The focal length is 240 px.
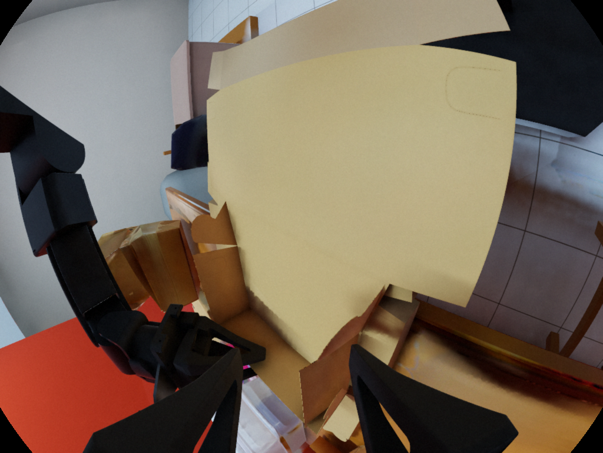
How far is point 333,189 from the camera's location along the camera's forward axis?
125 millimetres

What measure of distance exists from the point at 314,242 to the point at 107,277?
282mm

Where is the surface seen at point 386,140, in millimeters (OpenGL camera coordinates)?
(36, 37, -95)

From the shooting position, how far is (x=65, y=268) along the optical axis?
0.197 m

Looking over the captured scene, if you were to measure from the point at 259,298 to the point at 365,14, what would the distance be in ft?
0.844

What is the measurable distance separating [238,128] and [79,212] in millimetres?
252

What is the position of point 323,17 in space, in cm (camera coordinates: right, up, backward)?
(1.2, 11.1, -9.5)

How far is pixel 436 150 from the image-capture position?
80 mm

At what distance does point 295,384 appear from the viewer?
0.635 ft

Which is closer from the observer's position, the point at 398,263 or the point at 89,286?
the point at 398,263

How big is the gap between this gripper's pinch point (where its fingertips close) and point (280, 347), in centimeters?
15.3

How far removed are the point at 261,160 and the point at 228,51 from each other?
114 millimetres

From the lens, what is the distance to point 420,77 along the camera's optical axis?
0.245 feet

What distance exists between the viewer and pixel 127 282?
0.480 meters

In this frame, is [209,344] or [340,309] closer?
[340,309]

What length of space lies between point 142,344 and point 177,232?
0.287 m

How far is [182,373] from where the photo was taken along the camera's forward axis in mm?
186

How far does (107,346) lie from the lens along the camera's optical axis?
0.588 ft

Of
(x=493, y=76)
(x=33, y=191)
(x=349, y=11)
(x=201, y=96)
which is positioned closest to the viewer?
(x=493, y=76)

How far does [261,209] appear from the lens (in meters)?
0.185

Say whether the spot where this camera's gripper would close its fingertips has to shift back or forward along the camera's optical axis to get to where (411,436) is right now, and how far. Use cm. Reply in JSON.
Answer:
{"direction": "back", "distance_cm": 5.9}

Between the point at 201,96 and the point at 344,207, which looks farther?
the point at 201,96

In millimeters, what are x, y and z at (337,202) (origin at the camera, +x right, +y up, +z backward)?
(19, 12, -125)

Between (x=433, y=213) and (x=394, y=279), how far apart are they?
0.039 m

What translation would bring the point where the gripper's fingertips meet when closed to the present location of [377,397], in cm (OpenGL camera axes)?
(2.8, 0.3, 3.5)

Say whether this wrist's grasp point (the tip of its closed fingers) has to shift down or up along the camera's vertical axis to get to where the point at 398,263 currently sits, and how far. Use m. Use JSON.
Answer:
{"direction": "up", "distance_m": 0.042}

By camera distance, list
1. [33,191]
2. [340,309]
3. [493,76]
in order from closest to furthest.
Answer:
[493,76], [340,309], [33,191]
